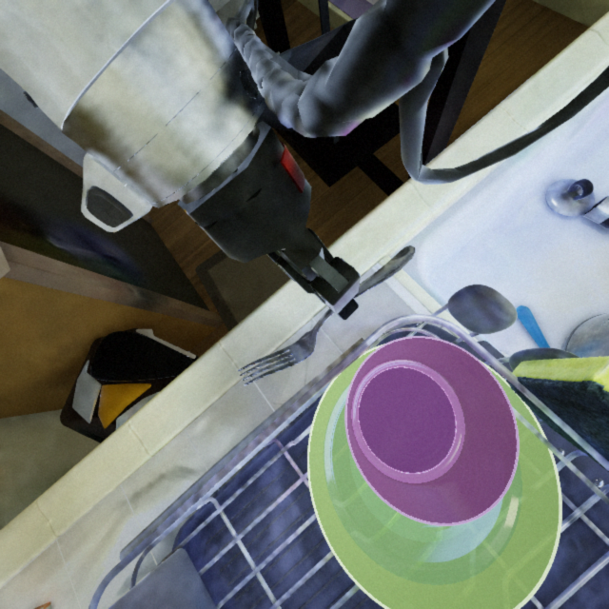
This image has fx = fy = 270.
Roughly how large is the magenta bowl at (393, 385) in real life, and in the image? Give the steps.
Physical size ≈ 12.1 cm
Opposite edges: (357, 468), (506, 394)
Size in pixels = √((506 - 357)² + (468 - 394)²) = 166 px
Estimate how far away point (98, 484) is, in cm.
34.4
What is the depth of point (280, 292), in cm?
34.8
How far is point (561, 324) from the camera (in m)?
0.443
